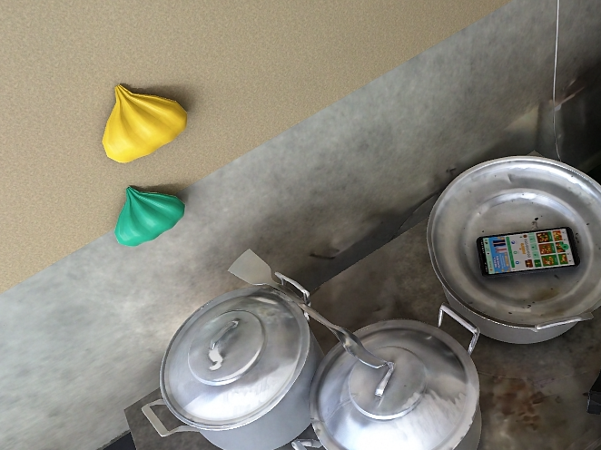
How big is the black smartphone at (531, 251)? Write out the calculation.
Real size ≈ 16.9 cm
Edge pixels: (478, 258), (576, 246)
Apparent size = √((576 − 478)² + (258 − 246)²) = 99 px
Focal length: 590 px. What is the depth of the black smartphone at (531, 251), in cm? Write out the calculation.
Distance = focal length × real size / apparent size = 590 × 16.9 / 99 = 100.7 cm
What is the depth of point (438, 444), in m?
0.855
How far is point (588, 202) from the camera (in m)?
1.050
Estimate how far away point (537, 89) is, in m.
1.426
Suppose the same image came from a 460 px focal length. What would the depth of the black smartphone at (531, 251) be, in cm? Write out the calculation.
Distance = focal length × real size / apparent size = 460 × 16.9 / 99 = 78.5 cm
